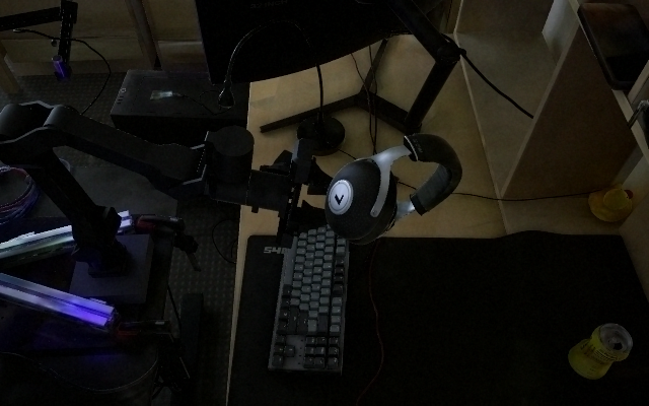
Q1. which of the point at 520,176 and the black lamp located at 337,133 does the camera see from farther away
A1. the black lamp located at 337,133

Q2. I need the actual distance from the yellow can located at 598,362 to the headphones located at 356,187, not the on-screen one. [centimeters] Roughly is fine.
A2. 58 cm

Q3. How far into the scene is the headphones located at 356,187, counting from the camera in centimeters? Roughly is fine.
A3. 67 cm

